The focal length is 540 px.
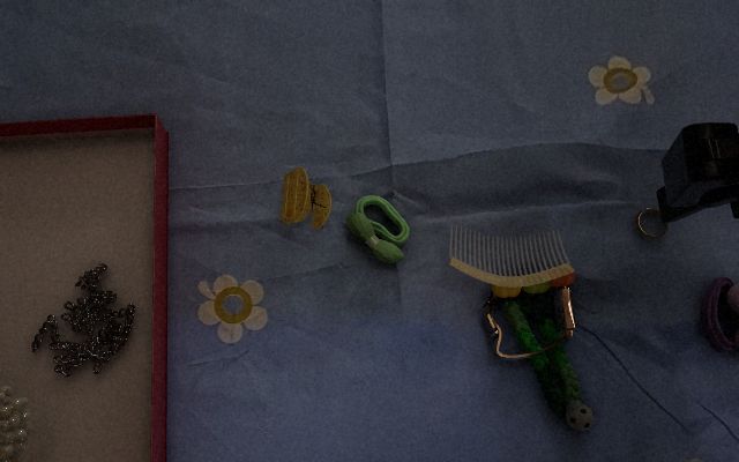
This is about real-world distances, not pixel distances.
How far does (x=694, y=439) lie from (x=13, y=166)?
1.668ft

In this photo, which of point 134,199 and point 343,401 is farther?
point 134,199

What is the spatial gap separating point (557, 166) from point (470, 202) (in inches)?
2.88

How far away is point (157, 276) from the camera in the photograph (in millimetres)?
353

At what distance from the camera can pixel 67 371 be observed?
13.92 inches

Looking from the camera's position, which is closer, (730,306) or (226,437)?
(226,437)

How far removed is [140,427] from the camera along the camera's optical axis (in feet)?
1.14

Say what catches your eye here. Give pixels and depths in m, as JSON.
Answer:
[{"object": "green braided strap", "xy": [573, 400], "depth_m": 0.353}, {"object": "purple bow hair tie", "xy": [716, 284], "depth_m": 0.373}, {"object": "green bow hair tie", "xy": [367, 228], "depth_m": 0.367}, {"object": "chain necklace", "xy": [91, 349], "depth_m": 0.350}]

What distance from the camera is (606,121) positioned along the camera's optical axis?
415mm

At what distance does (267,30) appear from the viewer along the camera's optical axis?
419 mm

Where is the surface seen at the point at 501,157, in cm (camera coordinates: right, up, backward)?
(9.9, 5.5, -40.2)

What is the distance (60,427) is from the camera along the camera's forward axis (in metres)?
0.34

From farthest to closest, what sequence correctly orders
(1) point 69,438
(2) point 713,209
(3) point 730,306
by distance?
(2) point 713,209 > (3) point 730,306 > (1) point 69,438

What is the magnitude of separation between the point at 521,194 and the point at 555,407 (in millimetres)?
151

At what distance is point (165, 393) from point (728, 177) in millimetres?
342

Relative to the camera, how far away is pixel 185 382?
35.7 centimetres

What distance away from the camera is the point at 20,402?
25.1 centimetres

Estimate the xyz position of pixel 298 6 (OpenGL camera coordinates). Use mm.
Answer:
(-56, 178, -424)
